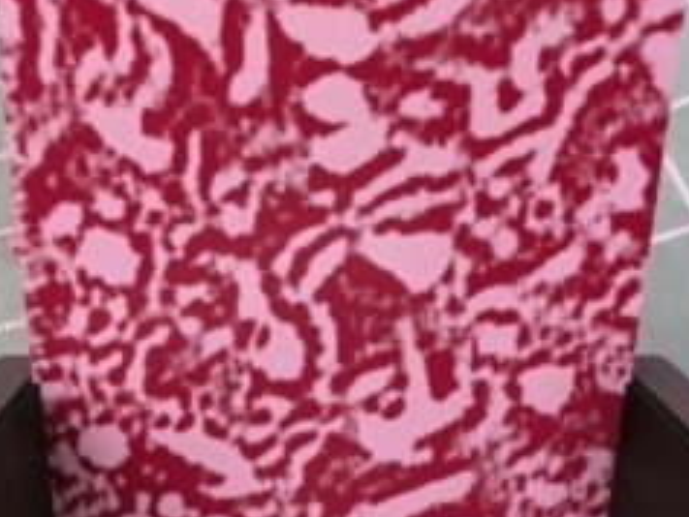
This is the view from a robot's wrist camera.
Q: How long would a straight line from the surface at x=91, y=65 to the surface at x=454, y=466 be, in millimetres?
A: 51 mm
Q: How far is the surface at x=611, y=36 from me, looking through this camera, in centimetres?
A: 6.1 cm
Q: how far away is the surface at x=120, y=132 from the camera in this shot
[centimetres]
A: 6.1 cm
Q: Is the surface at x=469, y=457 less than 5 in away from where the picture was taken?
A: yep
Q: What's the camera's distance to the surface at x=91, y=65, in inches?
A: 2.3 in
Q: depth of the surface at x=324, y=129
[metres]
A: 0.062 m
